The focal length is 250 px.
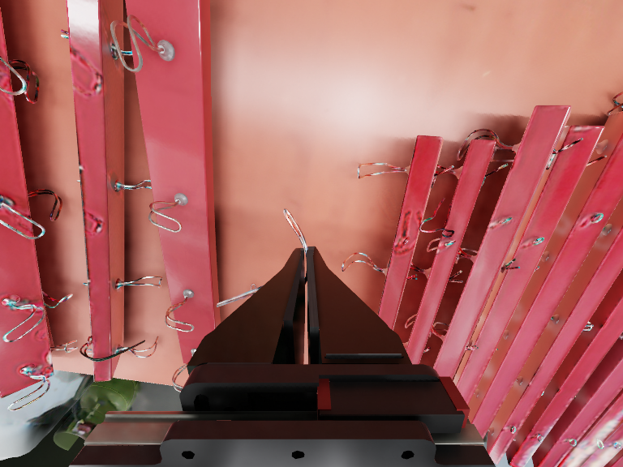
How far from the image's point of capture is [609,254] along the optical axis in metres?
0.19

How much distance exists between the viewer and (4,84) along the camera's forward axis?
0.16 meters

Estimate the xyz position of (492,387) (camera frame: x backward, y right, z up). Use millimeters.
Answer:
(-249, 184, -156)

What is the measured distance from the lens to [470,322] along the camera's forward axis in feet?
0.66

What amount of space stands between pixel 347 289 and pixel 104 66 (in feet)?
0.63

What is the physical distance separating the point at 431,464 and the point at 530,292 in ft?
0.82

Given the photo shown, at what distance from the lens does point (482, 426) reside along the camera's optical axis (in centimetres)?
26.8

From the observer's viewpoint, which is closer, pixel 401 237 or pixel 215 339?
pixel 215 339

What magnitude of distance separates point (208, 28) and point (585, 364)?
0.42 m

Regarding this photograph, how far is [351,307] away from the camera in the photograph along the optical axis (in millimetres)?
81

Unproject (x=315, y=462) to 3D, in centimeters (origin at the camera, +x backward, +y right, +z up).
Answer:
(-4.6, 0.1, -4.2)

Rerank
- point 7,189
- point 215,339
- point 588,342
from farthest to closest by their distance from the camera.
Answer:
point 588,342, point 7,189, point 215,339

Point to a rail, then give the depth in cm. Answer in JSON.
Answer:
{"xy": [530, 169], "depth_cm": 15.3}

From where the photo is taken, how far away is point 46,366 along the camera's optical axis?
0.828ft

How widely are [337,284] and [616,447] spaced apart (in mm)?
446

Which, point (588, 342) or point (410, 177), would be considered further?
point (588, 342)

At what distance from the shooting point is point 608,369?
0.23 meters

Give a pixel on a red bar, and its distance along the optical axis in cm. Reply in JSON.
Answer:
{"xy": [167, 25], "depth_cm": 13.9}

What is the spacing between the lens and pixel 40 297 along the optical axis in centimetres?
22.5
